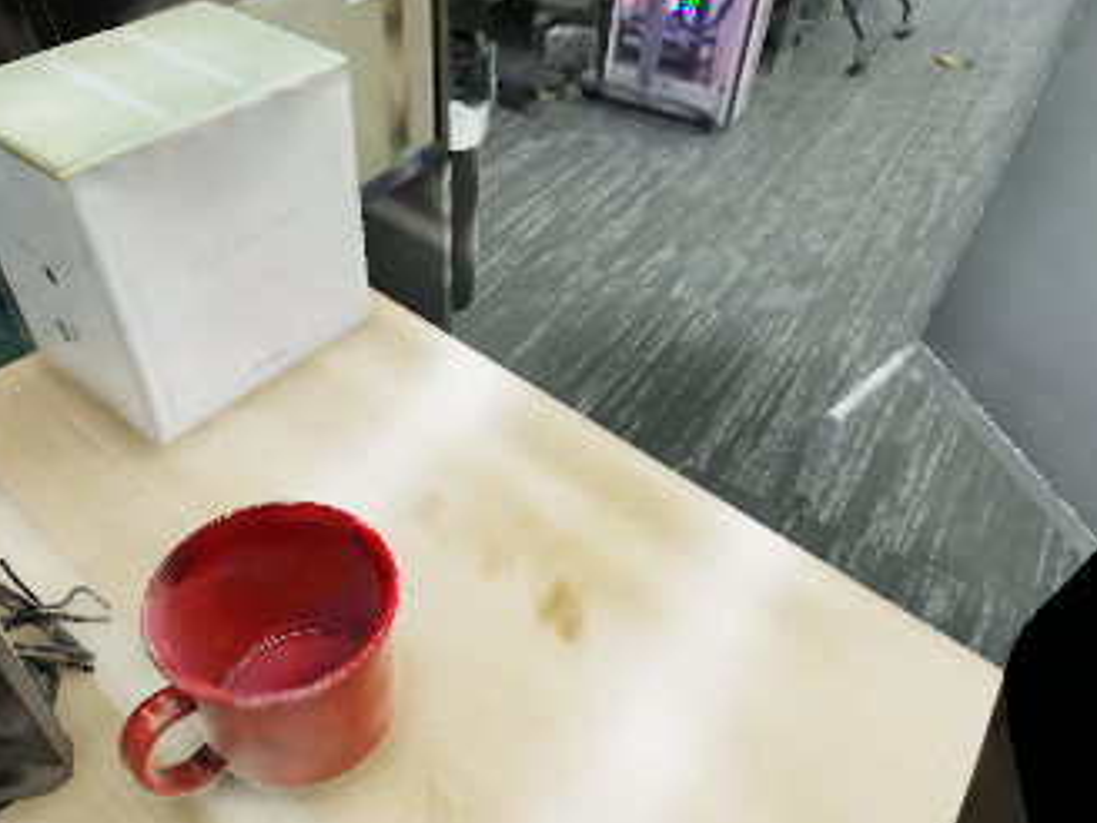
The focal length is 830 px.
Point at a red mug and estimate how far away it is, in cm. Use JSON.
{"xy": [282, 710], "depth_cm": 27.8}
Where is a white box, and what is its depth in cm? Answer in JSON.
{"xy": [229, 168], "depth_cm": 39.6}
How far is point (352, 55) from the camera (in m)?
1.038
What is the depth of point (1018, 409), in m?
1.546
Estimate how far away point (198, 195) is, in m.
0.391
